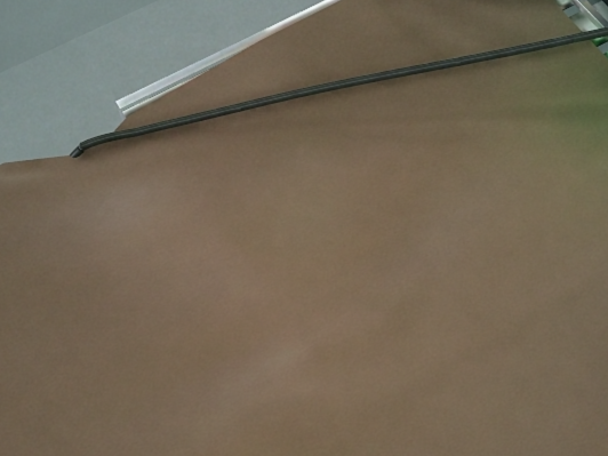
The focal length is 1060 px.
**Question:** Estimate how far from the lens the spot at pixel <129, 316> is. In meters, please.
**Answer:** Its depth is about 0.669 m.

**Question:** What's the depth of the spot at pixel <239, 61> in this frame? In meters, please.
**Answer:** Somewhere near 0.761 m.

**Question:** Is the spot at pixel <256, 92> more in the foreground than the spot at pixel <159, 454>? Write 1 for yes and 0 for no.
**Answer:** 0

**Question:** Let me know the depth of the spot at pixel <542, 186>. In meters, please.
**Answer:** It's roughly 0.702 m from the lens.

**Question:** How far does the spot at pixel <239, 61> sit from the spot at pixel <542, 186>? In meters, please.
**Answer:** They're about 0.233 m apart.

**Question:** Say the depth of the spot at pixel <52, 164>. In meters, please.
**Answer:** That's 0.727 m.

**Question:** Is the gap between the camera and the spot at pixel <170, 303> smaller than 1 m? Write 1 for yes and 0 for no.
**Answer:** 1

